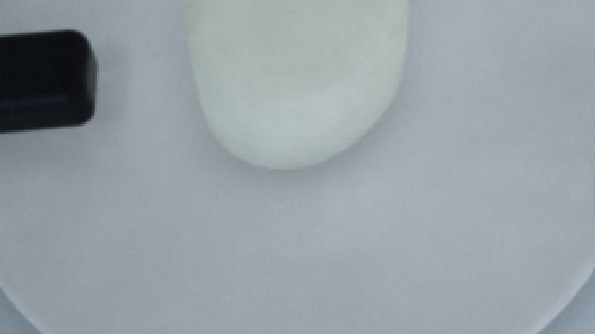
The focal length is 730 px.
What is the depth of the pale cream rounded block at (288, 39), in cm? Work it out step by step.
Real size ≈ 4.6 cm
Edge pixels: (188, 39), (405, 39)
Size in the image = 405 - 188 = 217 px
Depth = focal length × real size / size in the image = 730 × 4.6 / 217 = 15.5 cm
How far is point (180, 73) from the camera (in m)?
0.183
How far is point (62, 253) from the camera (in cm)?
15.1
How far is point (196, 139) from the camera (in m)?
0.173
